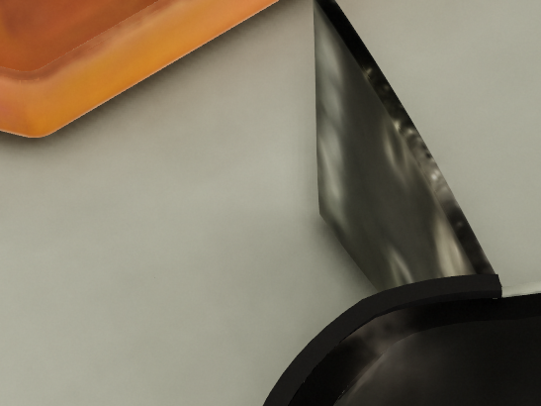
1. Looking at this photo, what's the depth of the thin dark panel at (392, 164)? Reply in plain English.
I'd say 59.1 centimeters.
2. how far between pixel (157, 135) and the thin dark panel at (392, 164)
Reply in plain English.
My estimate is 7.1 centimeters.
3. I want to know how far pixel (362, 293) is from the camera. Reply in plain English.
Looks like 63.1 centimeters.
4. Give an estimate of the distance between pixel (203, 186) and pixel (431, 367). Reply in plain English.
I get 8.9 centimeters.
5. Can you tell how far pixel (203, 186) is from the camera? Reply in plain English.
Estimated at 64.5 centimeters.
